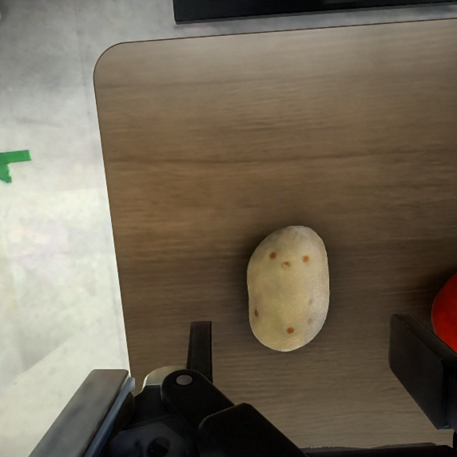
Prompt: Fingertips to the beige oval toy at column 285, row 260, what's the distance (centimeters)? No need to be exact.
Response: roughly 4 cm

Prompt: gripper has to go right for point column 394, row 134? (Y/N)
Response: Y

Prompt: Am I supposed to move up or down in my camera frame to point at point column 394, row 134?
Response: up

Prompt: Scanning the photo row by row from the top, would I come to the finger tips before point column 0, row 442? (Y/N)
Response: Y

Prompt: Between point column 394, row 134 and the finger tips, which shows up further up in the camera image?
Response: point column 394, row 134

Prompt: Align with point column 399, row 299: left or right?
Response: right

